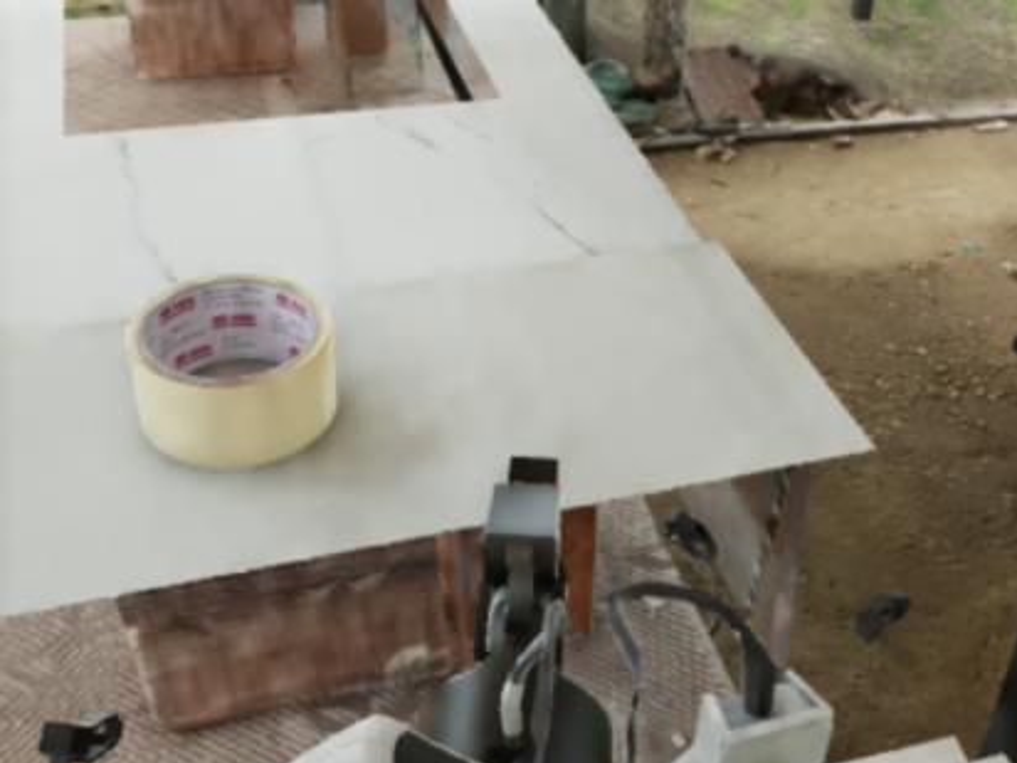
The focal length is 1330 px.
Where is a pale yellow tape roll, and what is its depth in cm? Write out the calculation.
Pixel: (248, 416)
Endpoints: (131, 370), (335, 370)
Size in the image = 335 - 131 = 204 px
Physical size ~ 9.0 cm
Distance = focal length * physical size / size in the image = 1330 * 9.0 / 204 = 58.7 cm
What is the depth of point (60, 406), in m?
0.636
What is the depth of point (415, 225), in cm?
80.6
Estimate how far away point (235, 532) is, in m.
0.576
